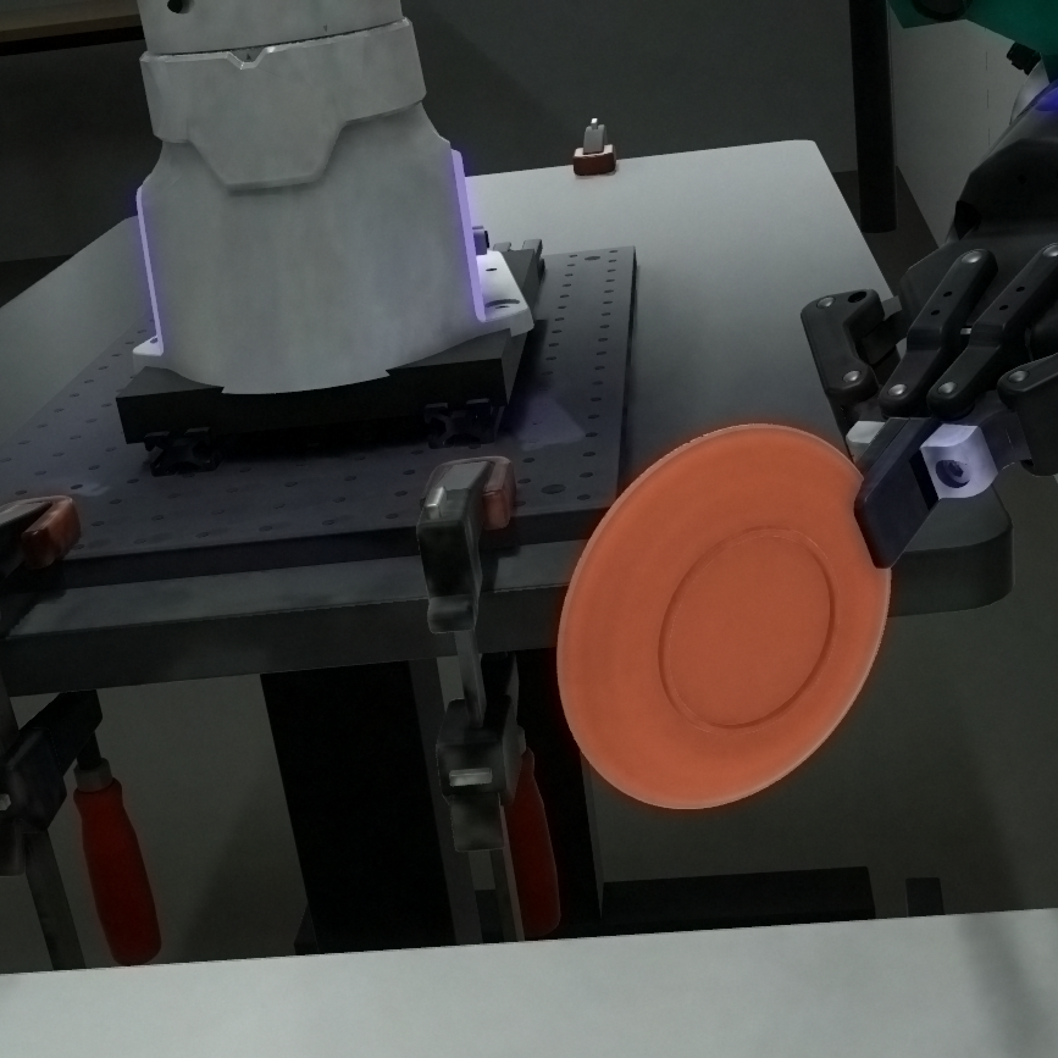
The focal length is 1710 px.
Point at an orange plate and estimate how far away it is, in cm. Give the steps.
Location: (740, 569)
Edge pixels: (633, 797), (814, 435)
Size in the image = √((814 - 633)² + (797 - 435)²) = 405 px
True size ≈ 9.7 cm
Depth = focal length · true size / size in the image = 1710 · 9.7 / 405 = 41.0 cm
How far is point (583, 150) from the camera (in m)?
1.392
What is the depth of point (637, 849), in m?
1.861
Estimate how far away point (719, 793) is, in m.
0.425
